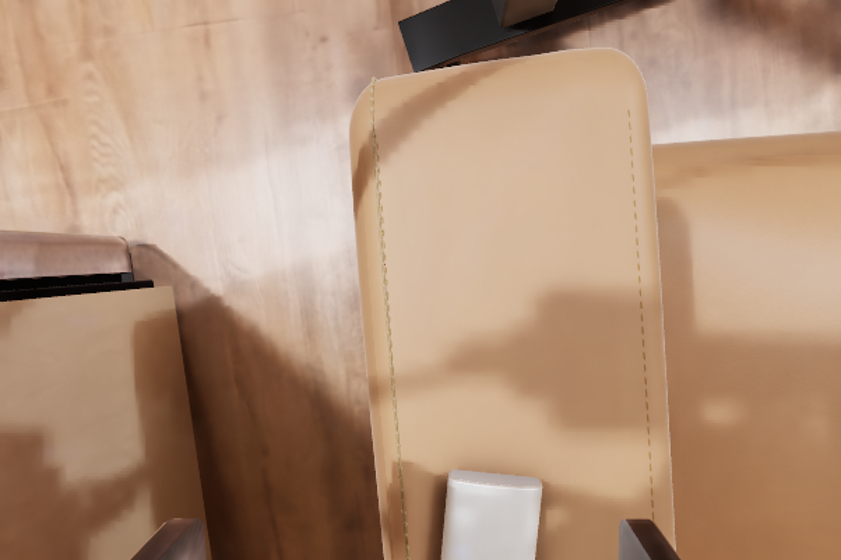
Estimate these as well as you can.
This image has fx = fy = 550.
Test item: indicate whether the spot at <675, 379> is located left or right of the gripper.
right
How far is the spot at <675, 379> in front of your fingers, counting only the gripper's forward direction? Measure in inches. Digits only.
11.5
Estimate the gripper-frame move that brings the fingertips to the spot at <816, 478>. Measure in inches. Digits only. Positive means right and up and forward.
(11.3, -4.1, 11.1)
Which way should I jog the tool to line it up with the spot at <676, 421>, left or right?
right
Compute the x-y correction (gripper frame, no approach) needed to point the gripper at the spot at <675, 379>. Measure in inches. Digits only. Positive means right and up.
(7.2, -1.2)
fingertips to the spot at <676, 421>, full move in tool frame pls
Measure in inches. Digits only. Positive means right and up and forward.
(7.3, -2.5, 11.5)
